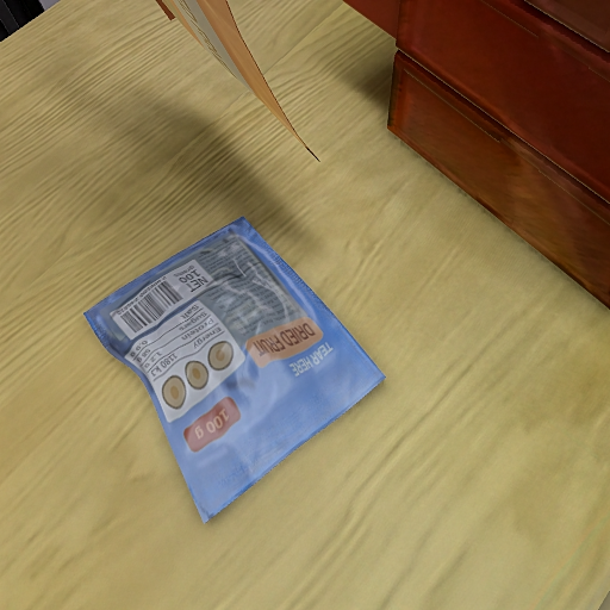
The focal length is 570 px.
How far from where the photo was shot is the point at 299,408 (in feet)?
1.114

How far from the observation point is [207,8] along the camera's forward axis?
0.226m

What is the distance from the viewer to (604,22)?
0.242 metres

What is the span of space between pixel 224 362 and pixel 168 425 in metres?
0.049

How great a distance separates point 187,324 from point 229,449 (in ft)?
0.271

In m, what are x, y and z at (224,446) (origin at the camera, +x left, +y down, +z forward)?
(0.047, 0.083, 0.332)

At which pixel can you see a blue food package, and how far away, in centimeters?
[265,338], 35.3 centimeters

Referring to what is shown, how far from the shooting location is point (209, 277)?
37.2 centimetres

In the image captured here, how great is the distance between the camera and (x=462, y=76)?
13.01 inches

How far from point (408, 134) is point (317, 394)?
202 mm

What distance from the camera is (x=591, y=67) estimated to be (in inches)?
10.21

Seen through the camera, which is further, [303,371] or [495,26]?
[303,371]

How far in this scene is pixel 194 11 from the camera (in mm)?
245

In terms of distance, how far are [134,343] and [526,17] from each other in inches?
11.09

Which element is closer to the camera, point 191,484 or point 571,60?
point 571,60

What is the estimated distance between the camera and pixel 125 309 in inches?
14.66

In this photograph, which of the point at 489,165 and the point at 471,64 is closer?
the point at 471,64

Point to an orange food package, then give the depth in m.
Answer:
(224,45), 0.254 m

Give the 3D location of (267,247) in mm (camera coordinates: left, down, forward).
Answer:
(26, -39, 386)
